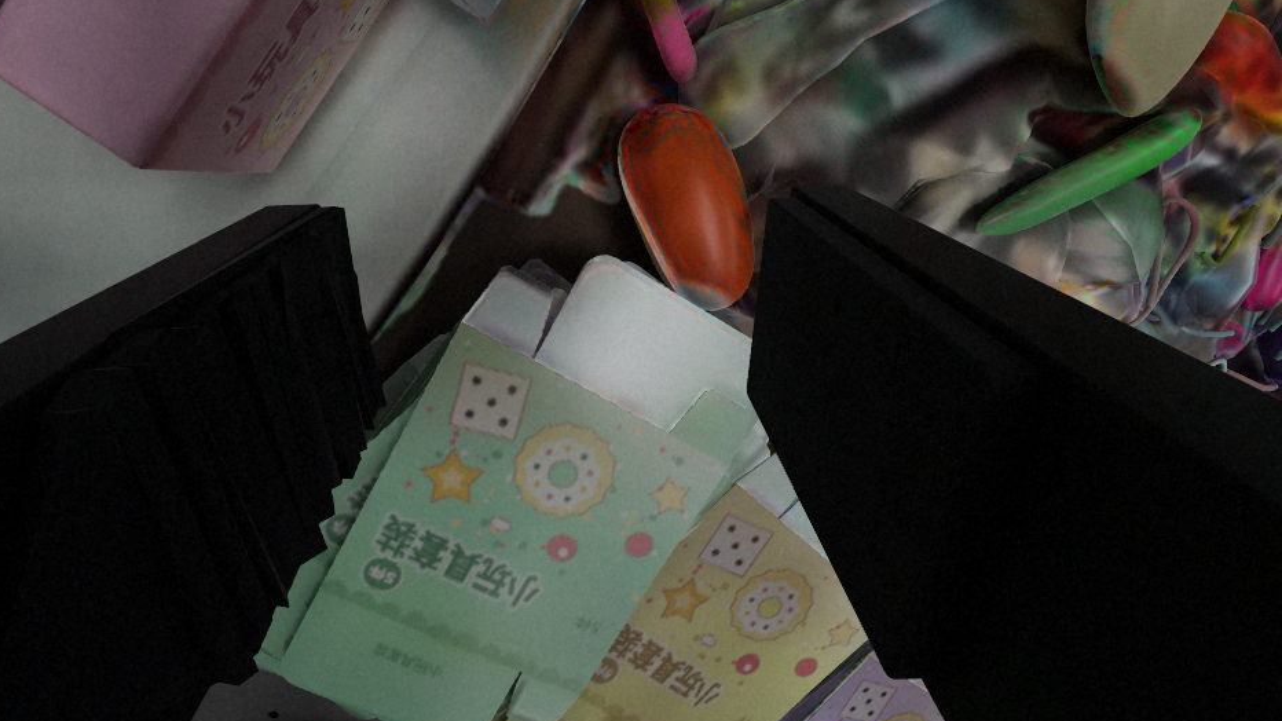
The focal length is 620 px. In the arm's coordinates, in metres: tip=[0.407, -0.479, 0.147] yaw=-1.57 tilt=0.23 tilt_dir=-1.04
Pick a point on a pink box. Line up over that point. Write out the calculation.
Pink box: at (178, 13)
Going straight down, the gripper lands at: (491, 206)
Offset right in the image ≈ -0.046 m
Offset up in the image ≈ 0.038 m
Image right, in the arm's axes = (cos(yaw), sin(yaw)) = (cos(-1.57), sin(-1.57)) = (0.001, -1.000)
Image up, in the arm's axes = (-sin(yaw), cos(yaw)) = (1.000, 0.001)
Move = offset right · image right + offset up · image up = -0.046 · (0.001, -1.000) + 0.038 · (1.000, 0.001) = (0.038, 0.046) m
Target = tip + move = (0.407, -0.479) + (0.038, 0.046) = (0.445, -0.433) m
Distance to move = √(0.038² + 0.046²) = 0.060 m
Lined up already (within 0.02 m)? 0.060 ≥ 0.02, so no
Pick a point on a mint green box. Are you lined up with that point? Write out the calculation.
Mint green box: at (477, 597)
Going straight down, the gripper lands at: (491, 206)
Offset right in the image ≈ -0.017 m
Offset up in the image ≈ -0.101 m
Image right, in the arm's axes = (cos(yaw), sin(yaw)) = (cos(-1.57), sin(-1.57)) = (0.001, -1.000)
Image up, in the arm's axes = (-sin(yaw), cos(yaw)) = (1.000, 0.001)
Move = offset right · image right + offset up · image up = -0.017 · (0.001, -1.000) + (-0.101) · (1.000, 0.001) = (-0.101, 0.017) m
Target = tip + move = (0.407, -0.479) + (-0.101, 0.017) = (0.306, -0.462) m
Distance to move = √((-0.101)² + 0.017²) = 0.102 m
Lined up (within 0.02 m)? 0.102 ≥ 0.02, so no
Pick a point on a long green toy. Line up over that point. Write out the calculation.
Long green toy: at (1080, 180)
Going straight down, the gripper lands at: (491, 206)
Offset right in the image ≈ 0.144 m
Offset up in the image ≈ 0.006 m
Image right, in the arm's axes = (cos(yaw), sin(yaw)) = (cos(-1.57), sin(-1.57)) = (0.001, -1.000)
Image up, in the arm's axes = (-sin(yaw), cos(yaw)) = (1.000, 0.001)
Move = offset right · image right + offset up · image up = 0.144 · (0.001, -1.000) + 0.006 · (1.000, 0.001) = (0.006, -0.144) m
Target = tip + move = (0.407, -0.479) + (0.006, -0.144) = (0.413, -0.623) m
Distance to move = √(0.006² + (-0.144)²) = 0.144 m
Lined up already (within 0.02 m)? 0.144 ≥ 0.02, so no
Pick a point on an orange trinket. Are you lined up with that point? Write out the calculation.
Orange trinket: at (711, 230)
Going straight down, the gripper lands at: (491, 206)
Offset right in the image ≈ 0.053 m
Offset up in the image ≈ -0.004 m
Image right, in the arm's axes = (cos(yaw), sin(yaw)) = (cos(-1.57), sin(-1.57)) = (0.001, -1.000)
Image up, in the arm's axes = (-sin(yaw), cos(yaw)) = (1.000, 0.001)
Move = offset right · image right + offset up · image up = 0.053 · (0.001, -1.000) + (-0.004) · (1.000, 0.001) = (-0.004, -0.053) m
Target = tip + move = (0.407, -0.479) + (-0.004, -0.053) = (0.403, -0.532) m
Distance to move = √((-0.004)² + (-0.053)²) = 0.053 m
Lined up (within 0.02 m)? 0.053 ≥ 0.02, so no
